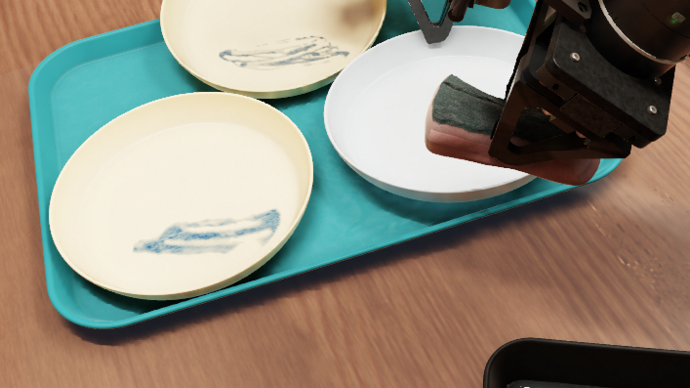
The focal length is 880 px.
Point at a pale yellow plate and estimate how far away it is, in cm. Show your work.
Position in the image: (187, 200)
Endpoints: (53, 239), (311, 153)
Size in the image = √((311 − 53)² + (239 − 153)²) = 272 px
Physical size ≈ 18.5 cm
Depth = focal length × physical size / size in the image = 880 × 18.5 / 272 = 59.9 cm
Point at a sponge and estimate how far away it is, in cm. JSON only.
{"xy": [454, 128], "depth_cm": 47.9}
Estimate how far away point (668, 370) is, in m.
0.484
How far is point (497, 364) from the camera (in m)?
0.489
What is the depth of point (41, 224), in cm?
61.0
